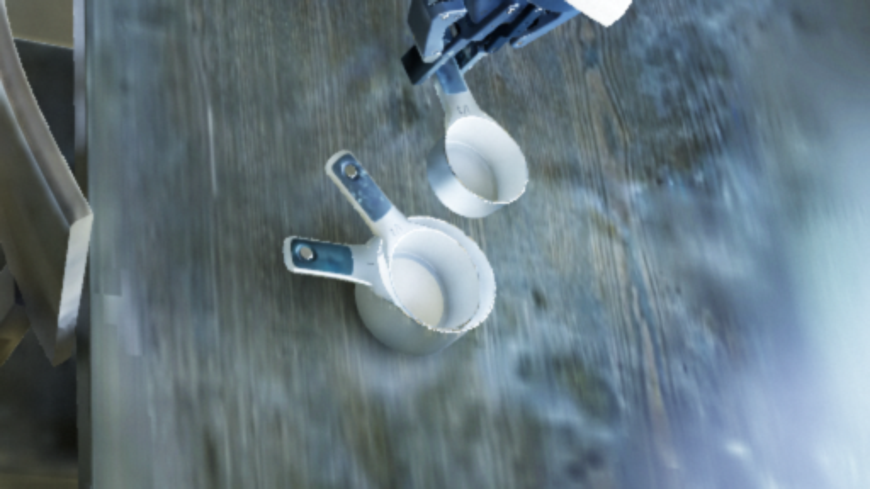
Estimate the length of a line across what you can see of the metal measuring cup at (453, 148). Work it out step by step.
True size: about 5.7 cm
Endpoints: (426, 169), (493, 120)
Size in the image = sqrt((493 - 426)^2 + (169 - 120)^2) = 83 px
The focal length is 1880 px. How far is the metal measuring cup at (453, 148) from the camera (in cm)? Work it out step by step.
Distance = focal length * true size / size in the image = 1880 * 5.7 / 83 = 129.1 cm
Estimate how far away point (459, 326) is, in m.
1.234
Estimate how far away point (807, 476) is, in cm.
135.7
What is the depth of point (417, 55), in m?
1.224
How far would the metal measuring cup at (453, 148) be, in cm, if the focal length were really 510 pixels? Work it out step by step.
Distance = focal length * true size / size in the image = 510 * 5.7 / 83 = 35.0 cm
